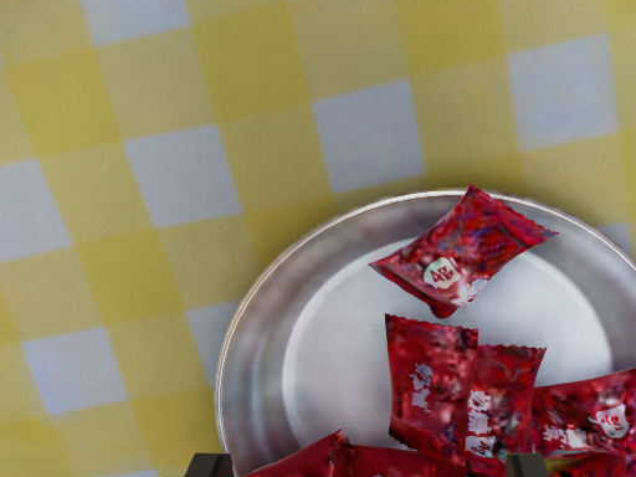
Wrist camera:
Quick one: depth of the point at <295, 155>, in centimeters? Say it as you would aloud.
twenty centimetres

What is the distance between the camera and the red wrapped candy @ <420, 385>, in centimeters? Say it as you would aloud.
twenty-one centimetres

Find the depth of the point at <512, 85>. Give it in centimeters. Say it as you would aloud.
nineteen centimetres

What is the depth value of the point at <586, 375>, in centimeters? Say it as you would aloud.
twenty-one centimetres

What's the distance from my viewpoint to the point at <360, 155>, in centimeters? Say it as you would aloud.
twenty centimetres

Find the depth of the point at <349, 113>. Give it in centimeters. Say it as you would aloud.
twenty centimetres

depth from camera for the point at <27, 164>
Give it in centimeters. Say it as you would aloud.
twenty-one centimetres

